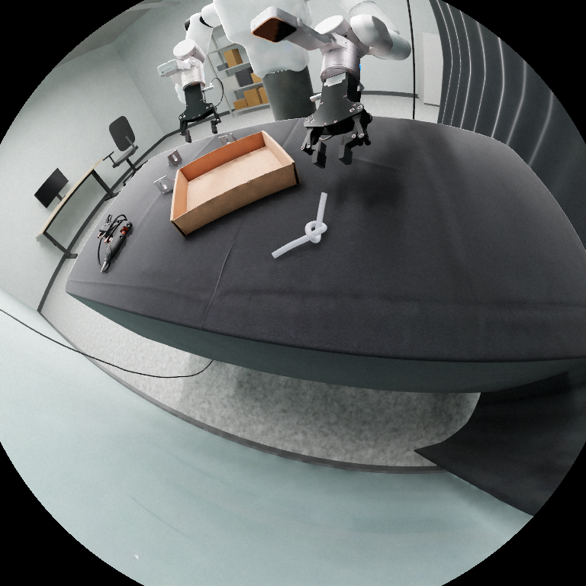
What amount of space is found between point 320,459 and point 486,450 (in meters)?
0.583

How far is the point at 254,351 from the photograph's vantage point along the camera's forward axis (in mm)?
277

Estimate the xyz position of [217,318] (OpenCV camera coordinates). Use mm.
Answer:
(-82, 28, 236)

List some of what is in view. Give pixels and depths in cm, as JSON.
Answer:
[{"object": "brown cardboard box", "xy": [227, 181], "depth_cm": 37.5}, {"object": "white knotted strip", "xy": [319, 230], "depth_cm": 24.5}]

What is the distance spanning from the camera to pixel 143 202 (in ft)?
1.497

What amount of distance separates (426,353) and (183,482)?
48.3cm

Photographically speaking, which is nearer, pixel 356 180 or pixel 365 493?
pixel 356 180

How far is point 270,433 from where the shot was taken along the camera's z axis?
0.805 meters

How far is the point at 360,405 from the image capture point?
0.786 m

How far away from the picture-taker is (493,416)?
46.8 cm

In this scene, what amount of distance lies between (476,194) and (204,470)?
0.774 meters

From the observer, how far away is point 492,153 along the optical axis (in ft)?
0.974

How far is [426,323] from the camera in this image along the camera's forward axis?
0.181 metres

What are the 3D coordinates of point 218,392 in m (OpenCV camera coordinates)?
(-0.342, 0.458, 0.935)

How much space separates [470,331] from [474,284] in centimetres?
5.5

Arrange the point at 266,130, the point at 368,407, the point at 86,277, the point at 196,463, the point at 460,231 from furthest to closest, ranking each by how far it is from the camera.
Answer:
the point at 368,407
the point at 266,130
the point at 196,463
the point at 86,277
the point at 460,231

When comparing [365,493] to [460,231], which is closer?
[460,231]

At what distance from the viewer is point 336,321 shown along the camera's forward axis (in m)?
0.203
